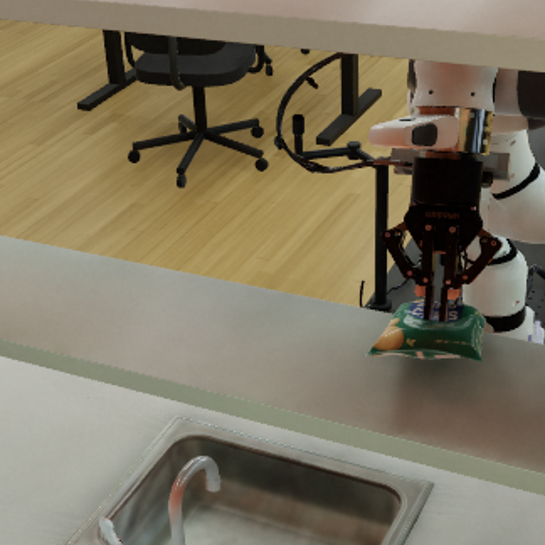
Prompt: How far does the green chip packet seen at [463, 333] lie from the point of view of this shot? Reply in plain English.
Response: The scene depth at the green chip packet seen at [463, 333] is 1.23 metres.

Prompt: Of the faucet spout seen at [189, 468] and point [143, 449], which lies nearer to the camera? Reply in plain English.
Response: Comparing the faucet spout seen at [189, 468] with point [143, 449], the nearer to the camera is the faucet spout seen at [189, 468].

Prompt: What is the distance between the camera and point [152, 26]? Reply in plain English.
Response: The range from the camera to point [152, 26] is 1.09 metres.

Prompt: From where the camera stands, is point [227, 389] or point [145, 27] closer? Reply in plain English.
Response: Between point [145, 27] and point [227, 389], the nearer to the camera turns out to be point [145, 27].

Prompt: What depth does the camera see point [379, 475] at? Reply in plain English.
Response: Seen from the camera, point [379, 475] lies at a depth of 1.91 metres.

